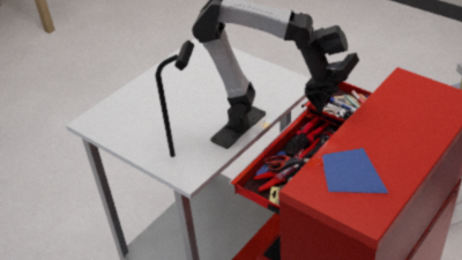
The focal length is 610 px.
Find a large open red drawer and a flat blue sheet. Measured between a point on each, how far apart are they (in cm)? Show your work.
Large open red drawer: at (245, 179), depth ≈ 167.9 cm
Flat blue sheet: at (342, 178), depth ≈ 146.2 cm
Gap across the image ≈ 23.7 cm
Depth gap = 167.9 - 146.2 = 21.7 cm
Straight-line distance = sqrt(gap across the image^2 + depth gap^2) = sqrt(23.7^2 + 21.7^2) = 32.1 cm
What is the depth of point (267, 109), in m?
1.927
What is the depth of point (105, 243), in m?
2.699
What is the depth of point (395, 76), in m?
1.751
